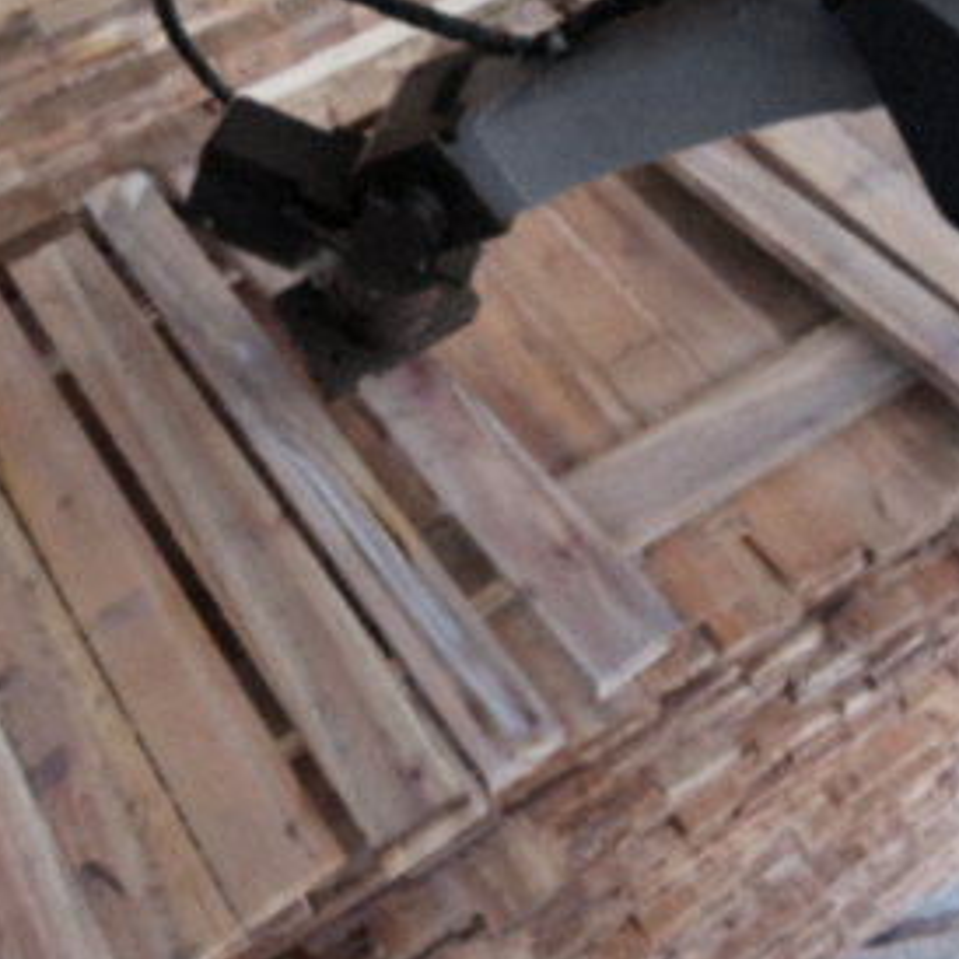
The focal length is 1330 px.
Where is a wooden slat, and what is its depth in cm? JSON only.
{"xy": [582, 568], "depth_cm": 69.6}
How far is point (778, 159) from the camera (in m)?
0.909
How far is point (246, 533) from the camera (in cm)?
74.2
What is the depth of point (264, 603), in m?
0.713
